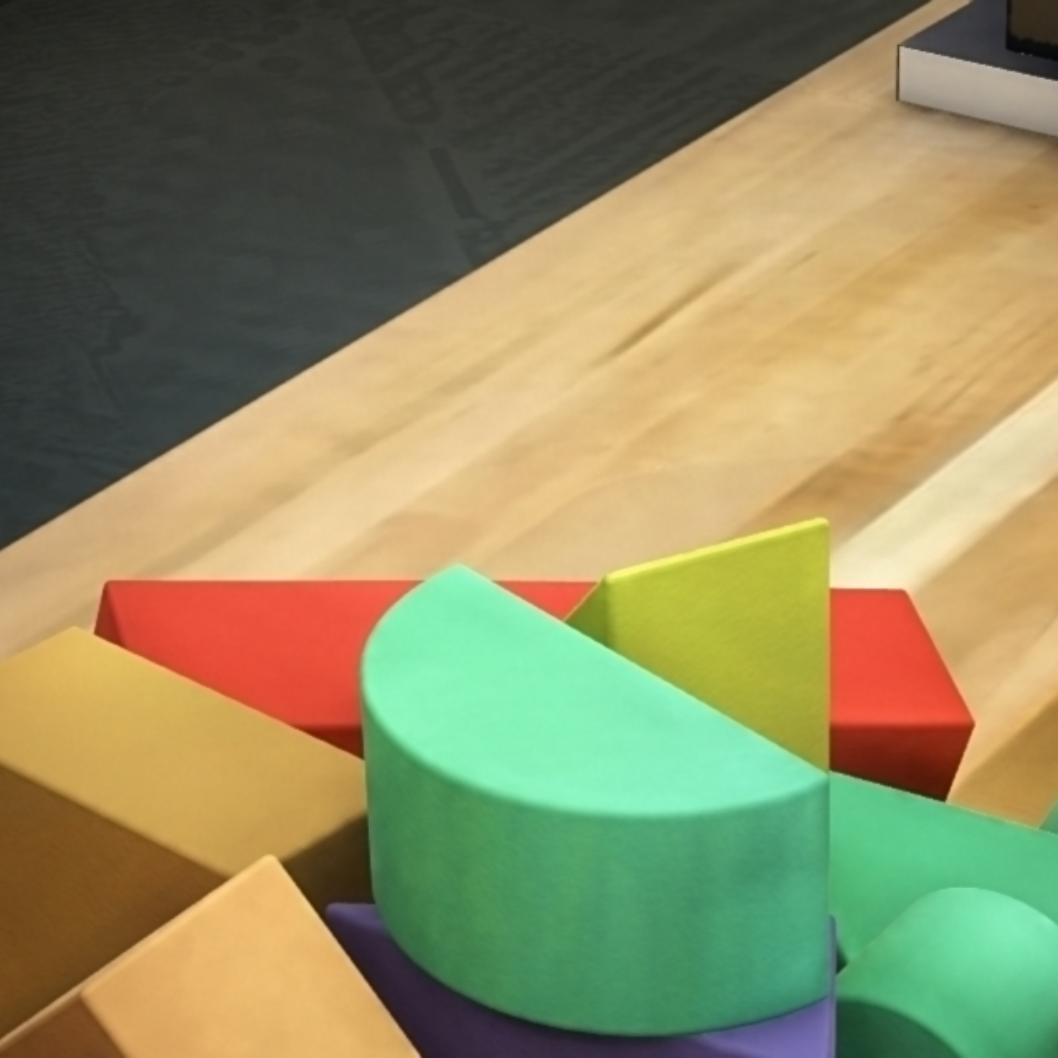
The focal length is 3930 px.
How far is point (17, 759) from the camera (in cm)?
58.5
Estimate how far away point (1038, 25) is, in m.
1.204
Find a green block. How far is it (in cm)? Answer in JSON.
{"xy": [557, 759], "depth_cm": 51.8}
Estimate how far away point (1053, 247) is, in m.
1.129
